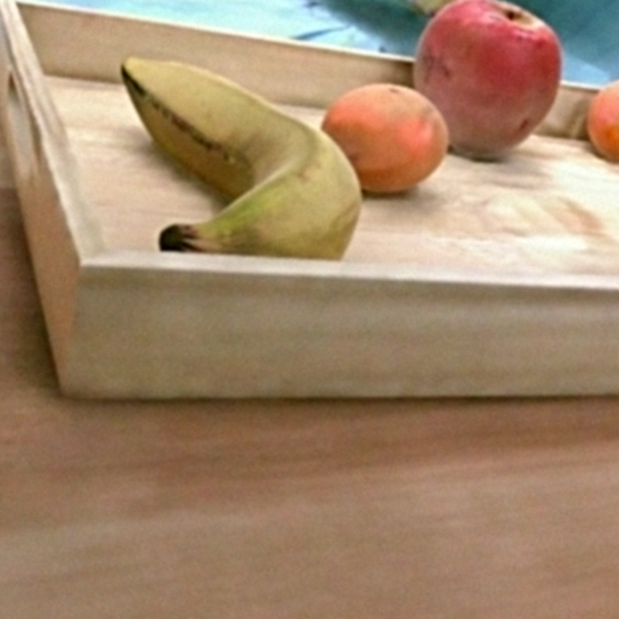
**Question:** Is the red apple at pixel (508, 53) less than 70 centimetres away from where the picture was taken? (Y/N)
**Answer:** Y

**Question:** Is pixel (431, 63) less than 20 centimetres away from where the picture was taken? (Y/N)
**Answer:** N

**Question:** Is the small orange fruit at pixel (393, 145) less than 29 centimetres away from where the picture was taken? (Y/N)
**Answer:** N

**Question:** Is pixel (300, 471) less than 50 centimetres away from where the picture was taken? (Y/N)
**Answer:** Y

